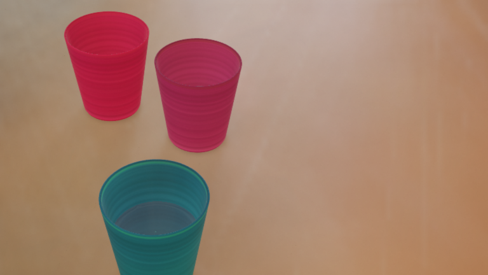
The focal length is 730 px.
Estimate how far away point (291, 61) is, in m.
0.785
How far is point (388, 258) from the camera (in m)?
0.575
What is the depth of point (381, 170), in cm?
65.6
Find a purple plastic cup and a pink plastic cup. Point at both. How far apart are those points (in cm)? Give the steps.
Purple plastic cup: pixel (198, 65), depth ≈ 67.0 cm
Pink plastic cup: pixel (98, 39), depth ≈ 69.5 cm
Gap across the image ≈ 10.1 cm
Depth gap = 69.5 − 67.0 = 2.5 cm
Straight-line distance = √(gap across the image² + depth gap²) = √(10.1² + 2.5²) = 10.4 cm
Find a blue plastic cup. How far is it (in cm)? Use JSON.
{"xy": [173, 194], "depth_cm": 54.1}
